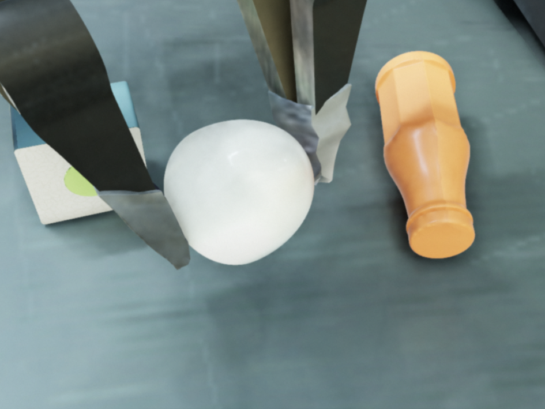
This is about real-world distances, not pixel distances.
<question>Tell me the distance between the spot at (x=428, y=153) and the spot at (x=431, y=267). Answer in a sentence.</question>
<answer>It's about 3.7 cm.</answer>
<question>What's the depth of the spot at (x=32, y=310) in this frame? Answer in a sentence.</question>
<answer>I'd estimate 20.8 cm.</answer>
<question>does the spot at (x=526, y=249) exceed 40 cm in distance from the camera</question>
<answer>no</answer>
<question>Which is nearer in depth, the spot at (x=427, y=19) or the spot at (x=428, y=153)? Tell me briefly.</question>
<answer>The spot at (x=428, y=153), it seems.</answer>
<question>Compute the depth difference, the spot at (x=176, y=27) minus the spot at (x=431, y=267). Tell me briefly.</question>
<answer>Around 7.6 cm deeper.</answer>
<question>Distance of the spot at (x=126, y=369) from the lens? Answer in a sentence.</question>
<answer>It's 19.6 cm away.</answer>
